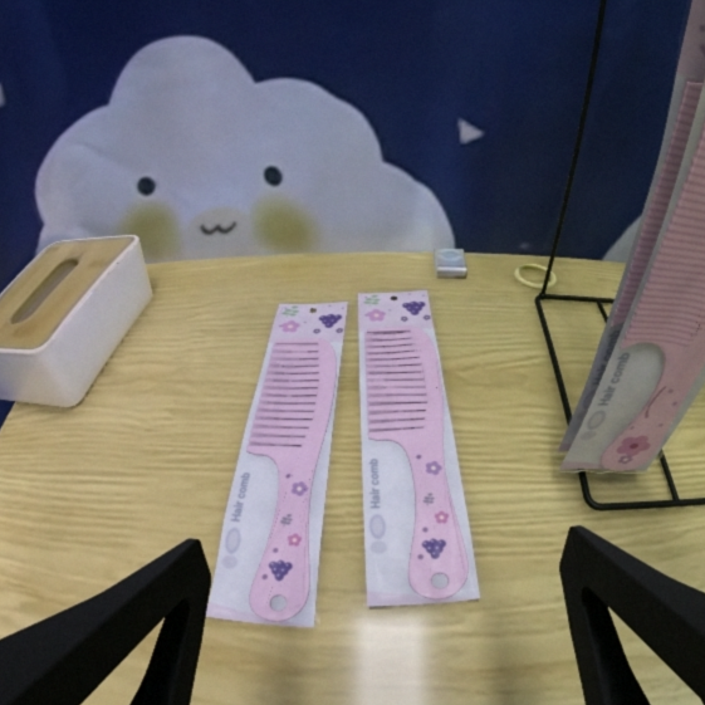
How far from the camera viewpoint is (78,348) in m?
0.338

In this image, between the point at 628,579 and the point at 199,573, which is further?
the point at 199,573

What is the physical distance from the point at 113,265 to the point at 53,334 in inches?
3.39

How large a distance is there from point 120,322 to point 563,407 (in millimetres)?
361

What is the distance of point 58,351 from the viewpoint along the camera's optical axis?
0.314 meters

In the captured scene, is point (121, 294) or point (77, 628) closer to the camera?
point (77, 628)

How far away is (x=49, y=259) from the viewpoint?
40.3cm

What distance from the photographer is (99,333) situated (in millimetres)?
364

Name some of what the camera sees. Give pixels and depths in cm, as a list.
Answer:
- white tissue box (111,304): 37.5 cm
- pink comb (289,468): 28.6 cm

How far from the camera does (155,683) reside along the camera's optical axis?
3.19 inches

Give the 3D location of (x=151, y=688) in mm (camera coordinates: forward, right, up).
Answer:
(80, -45, -69)

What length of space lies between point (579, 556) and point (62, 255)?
474 mm

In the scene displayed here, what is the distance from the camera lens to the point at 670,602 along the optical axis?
0.057m

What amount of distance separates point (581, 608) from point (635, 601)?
0.024m

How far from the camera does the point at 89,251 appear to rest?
0.401 m

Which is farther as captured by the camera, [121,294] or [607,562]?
[121,294]

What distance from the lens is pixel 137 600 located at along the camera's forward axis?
0.074 meters

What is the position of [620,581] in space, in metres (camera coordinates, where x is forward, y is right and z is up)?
(0.071, 0.048, -0.041)
